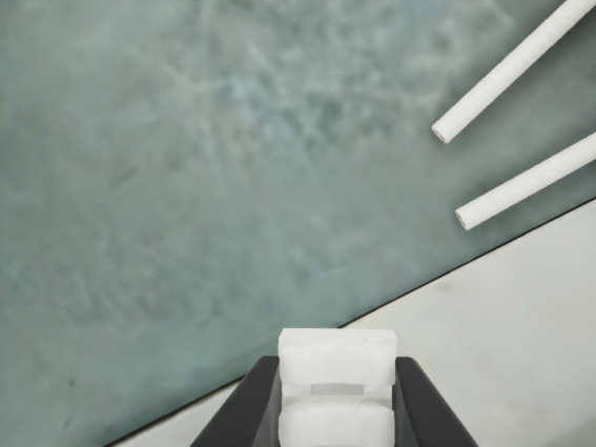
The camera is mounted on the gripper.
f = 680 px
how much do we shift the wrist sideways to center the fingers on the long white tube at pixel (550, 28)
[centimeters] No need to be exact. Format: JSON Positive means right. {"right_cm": 5}
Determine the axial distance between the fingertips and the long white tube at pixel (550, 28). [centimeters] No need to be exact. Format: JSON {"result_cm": 9}
